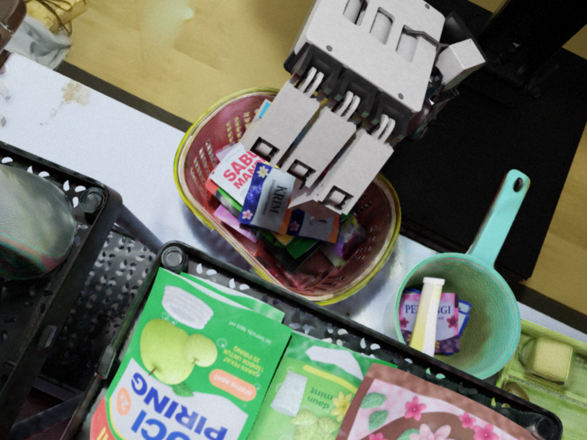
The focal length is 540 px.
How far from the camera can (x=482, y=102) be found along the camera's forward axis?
4.011 feet

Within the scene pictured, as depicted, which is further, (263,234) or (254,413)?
(263,234)

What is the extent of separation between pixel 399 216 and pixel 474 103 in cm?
68.4

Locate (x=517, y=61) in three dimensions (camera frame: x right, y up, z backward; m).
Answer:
(0.490, 0.347, -1.182)

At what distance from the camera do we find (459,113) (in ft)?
3.966

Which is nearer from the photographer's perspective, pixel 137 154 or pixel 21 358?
pixel 21 358

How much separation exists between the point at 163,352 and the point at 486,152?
97.7 cm

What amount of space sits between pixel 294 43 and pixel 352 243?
13.86 inches

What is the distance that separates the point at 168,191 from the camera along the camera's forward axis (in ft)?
2.488

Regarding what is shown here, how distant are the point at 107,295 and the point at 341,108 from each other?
43.9cm

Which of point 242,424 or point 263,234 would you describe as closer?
point 242,424

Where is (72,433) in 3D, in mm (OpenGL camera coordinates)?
(-164, -158, -396)

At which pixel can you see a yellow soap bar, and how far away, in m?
(551, 364), 0.706 m

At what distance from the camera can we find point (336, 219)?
2.218 ft

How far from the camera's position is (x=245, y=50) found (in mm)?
1604

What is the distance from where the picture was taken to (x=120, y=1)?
62.74 inches

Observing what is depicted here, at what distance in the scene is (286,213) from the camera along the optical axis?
0.667 meters

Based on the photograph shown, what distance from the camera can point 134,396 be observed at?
0.400m
